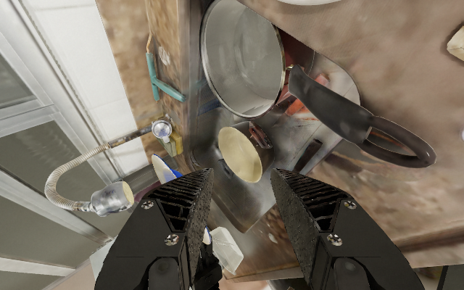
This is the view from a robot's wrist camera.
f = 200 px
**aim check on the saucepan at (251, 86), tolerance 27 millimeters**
No.

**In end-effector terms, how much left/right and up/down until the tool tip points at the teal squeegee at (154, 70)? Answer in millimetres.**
186 to the left, 72 up

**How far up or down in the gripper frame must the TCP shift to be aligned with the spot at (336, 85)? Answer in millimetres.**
49 up

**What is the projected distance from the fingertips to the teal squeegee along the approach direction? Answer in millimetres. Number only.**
354

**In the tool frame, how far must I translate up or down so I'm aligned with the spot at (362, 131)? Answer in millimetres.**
22 up

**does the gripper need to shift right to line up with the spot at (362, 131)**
Yes.

